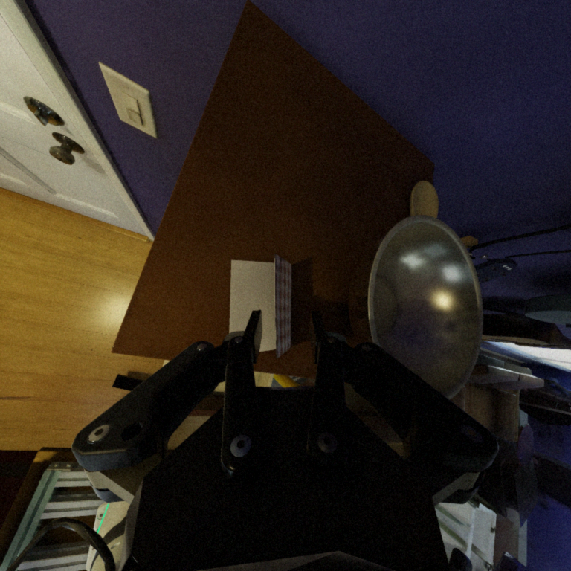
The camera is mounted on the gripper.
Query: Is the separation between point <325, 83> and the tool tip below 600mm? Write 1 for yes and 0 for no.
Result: 1
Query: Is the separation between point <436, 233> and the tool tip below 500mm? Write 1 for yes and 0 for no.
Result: 1
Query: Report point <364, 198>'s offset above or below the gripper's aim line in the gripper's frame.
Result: up: 96mm
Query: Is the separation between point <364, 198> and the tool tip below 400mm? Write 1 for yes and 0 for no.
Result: 1
